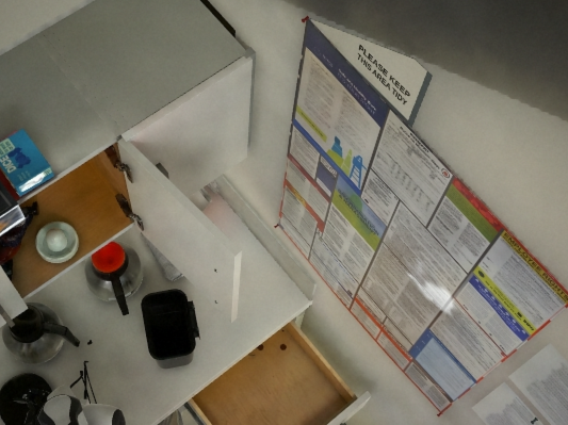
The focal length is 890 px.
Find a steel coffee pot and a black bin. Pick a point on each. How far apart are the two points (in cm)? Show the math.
Steel coffee pot: pixel (119, 280), depth: about 246.6 cm
Black bin: pixel (173, 323), depth: about 259.5 cm
Difference in the image plane: about 18.9 cm
Depth difference = 259.5 - 246.6 = 12.9 cm
Total distance = sqrt(difference in the image plane^2 + depth difference^2) = sqrt(18.9^2 + 12.9^2) = 22.9 cm
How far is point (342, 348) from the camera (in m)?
2.70
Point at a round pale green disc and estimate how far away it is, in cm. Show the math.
Pixel: (61, 238)
Edge pixels: (41, 257), (72, 226)
Size in the image = sqrt((72 - 41)^2 + (257 - 226)^2) = 44 px
Actual size: about 10.2 cm
Distance = focal length * actual size / size in the image = 890 * 10.2 / 44 = 206.3 cm
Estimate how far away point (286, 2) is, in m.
1.65
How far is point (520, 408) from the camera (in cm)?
185.7
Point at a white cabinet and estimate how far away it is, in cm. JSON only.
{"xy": [193, 150], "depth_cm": 205.1}
